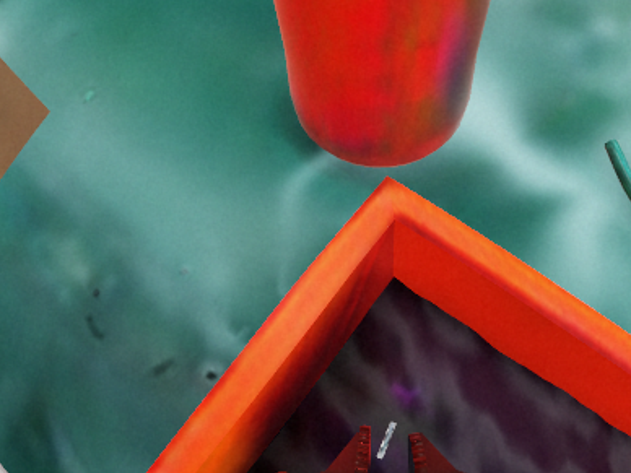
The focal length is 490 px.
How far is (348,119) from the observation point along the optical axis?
0.520ft

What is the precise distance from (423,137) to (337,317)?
7.5 cm

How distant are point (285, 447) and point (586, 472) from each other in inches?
3.94

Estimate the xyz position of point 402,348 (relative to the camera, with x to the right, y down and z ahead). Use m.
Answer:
(0.028, 0.037, 0.154)

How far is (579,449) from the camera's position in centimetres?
13.3

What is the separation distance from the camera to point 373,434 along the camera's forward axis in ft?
0.47

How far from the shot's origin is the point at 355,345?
0.16 metres

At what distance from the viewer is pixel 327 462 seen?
144 mm

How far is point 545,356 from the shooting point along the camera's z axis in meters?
0.13

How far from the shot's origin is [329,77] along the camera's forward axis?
143mm

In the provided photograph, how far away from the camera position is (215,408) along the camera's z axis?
0.11m

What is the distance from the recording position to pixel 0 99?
0.08 metres

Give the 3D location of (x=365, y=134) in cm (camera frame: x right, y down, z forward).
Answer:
(1.7, -3.5, 16.3)

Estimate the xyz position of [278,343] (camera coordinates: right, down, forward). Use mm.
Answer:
(-9, 26, 115)
